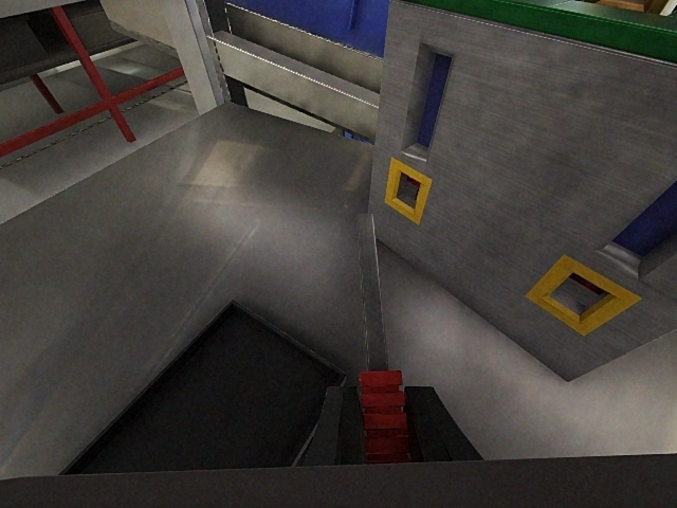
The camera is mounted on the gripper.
what is distance of the grey rectangular block at <570, 126> to the camera

11.2 cm

Find the distance between the spot at pixel <91, 482> and the camera.

1.8 cm

How far does the spot at pixel <376, 205> lie from the point of view of this shot?

23.0 cm

Is the spot at pixel <281, 123> at a shallower depth than the spot at pixel <158, 467>? True or false?

False

Less than 15 cm from the camera: is that where the spot at pixel <460, 255> is? True or false?

False

Can you tell if the spot at pixel <412, 459> is more than 20 cm away from the camera? True or false?

False

How far apart, point to point, are the grey rectangular block at <570, 126> and the spot at pixel <412, 459>?

14.0 cm

What's the camera depth reading for the spot at pixel <170, 205>?

28.0 cm

